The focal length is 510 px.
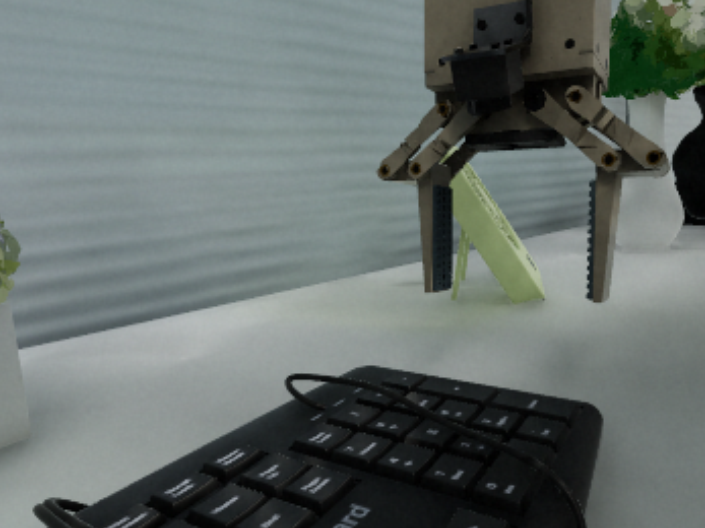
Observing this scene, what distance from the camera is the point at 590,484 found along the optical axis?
0.532ft

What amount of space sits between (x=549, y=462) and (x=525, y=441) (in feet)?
0.042

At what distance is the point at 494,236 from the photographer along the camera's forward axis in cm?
42.5

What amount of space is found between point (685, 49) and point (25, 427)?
2.145 feet

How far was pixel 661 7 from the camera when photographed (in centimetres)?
50.8

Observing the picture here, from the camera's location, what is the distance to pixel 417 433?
0.649 feet

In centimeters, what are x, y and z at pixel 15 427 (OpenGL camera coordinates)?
(-15.0, -8.2, -30.8)

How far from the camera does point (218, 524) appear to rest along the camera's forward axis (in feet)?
0.549

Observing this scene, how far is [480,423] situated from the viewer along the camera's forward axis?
197mm

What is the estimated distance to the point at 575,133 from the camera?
0.205m

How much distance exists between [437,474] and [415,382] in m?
0.076

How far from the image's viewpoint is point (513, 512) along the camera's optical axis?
148 millimetres

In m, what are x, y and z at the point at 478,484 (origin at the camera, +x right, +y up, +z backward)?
(0.047, -0.072, -0.160)

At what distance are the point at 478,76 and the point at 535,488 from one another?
156 millimetres
